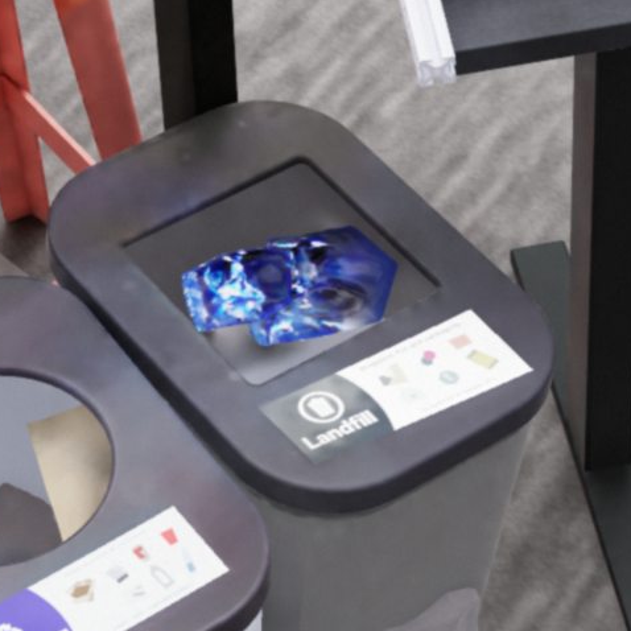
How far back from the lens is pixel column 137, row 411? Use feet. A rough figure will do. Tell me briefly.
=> Approximately 8 ft.
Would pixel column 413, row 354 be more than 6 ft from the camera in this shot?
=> yes
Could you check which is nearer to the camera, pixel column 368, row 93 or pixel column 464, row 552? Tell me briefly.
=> Should be pixel column 464, row 552.
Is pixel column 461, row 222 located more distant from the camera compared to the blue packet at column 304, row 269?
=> yes
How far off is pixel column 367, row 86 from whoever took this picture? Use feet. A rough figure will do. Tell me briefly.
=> 11 ft, roughly.
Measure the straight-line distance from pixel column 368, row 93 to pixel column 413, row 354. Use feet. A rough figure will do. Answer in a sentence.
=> I get 3 ft.
